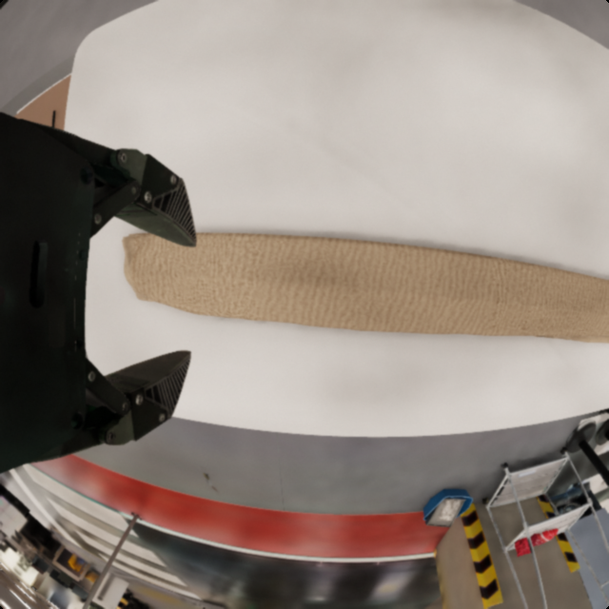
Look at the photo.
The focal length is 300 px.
The grey tray at (440, 506) lies at roughly 55.5 inches from the camera.
The distance from the camera to the rack at (513, 488) is 45.9 inches.
Of the spot at pixel (133, 415) and the long brown towel strip at (410, 289), the lower depth value goes to the spot at pixel (133, 415).
The spot at pixel (446, 46) is at a depth of 8.0 inches.
